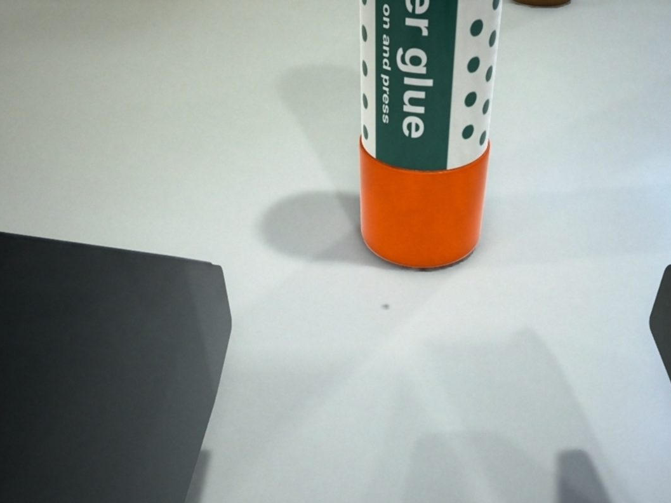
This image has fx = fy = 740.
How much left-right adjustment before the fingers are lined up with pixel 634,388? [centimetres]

3.9 cm to the right.

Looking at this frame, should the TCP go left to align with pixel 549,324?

Nope.

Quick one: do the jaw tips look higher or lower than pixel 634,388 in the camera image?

Higher.

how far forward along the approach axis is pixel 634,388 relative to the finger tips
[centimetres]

About 1.4 cm.

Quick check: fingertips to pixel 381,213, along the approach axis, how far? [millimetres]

About 52 mm.

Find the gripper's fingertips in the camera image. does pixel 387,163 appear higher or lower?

Higher.

